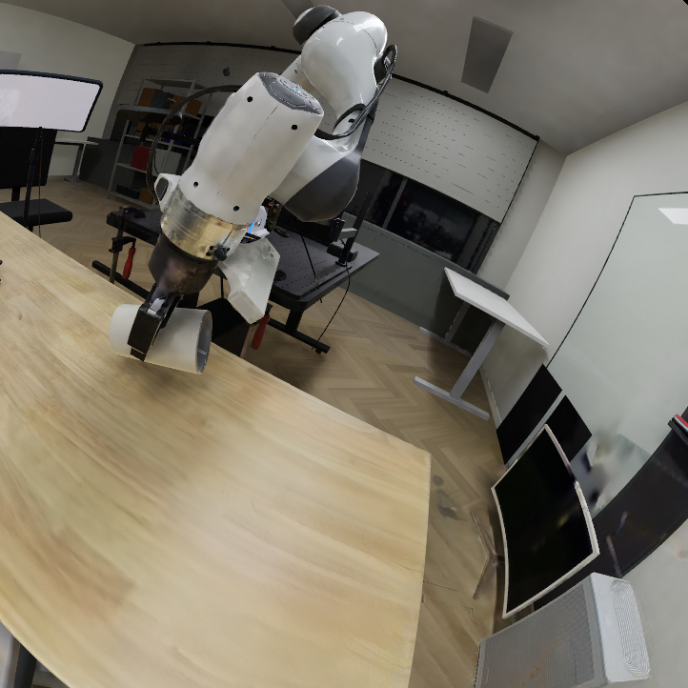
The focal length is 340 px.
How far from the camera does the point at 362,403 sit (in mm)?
1885

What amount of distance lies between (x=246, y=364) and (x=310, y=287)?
1.060 feet

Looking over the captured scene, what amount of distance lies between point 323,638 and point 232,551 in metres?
0.119

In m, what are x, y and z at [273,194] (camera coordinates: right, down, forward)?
(-0.080, -0.170, 0.353)

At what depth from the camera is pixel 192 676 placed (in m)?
0.146

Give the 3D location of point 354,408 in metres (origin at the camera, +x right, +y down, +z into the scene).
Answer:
(0.055, 0.349, 1.810)

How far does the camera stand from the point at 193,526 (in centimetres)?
27.1

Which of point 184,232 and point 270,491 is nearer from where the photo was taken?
point 184,232

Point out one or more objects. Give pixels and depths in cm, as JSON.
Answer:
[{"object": "monitor", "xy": [549, 505], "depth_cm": 100.6}, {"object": "boxy appliance", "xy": [572, 637], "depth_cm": 47.5}]

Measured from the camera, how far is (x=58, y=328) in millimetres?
402

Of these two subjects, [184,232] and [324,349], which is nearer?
[184,232]

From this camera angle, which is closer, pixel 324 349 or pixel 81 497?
pixel 81 497

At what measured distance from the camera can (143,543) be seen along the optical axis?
0.229 metres

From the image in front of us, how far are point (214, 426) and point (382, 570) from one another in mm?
268

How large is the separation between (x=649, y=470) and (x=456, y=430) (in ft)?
4.260

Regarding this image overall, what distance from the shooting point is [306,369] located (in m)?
1.967

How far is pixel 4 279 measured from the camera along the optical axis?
1.356 ft

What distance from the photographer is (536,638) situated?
1.896ft
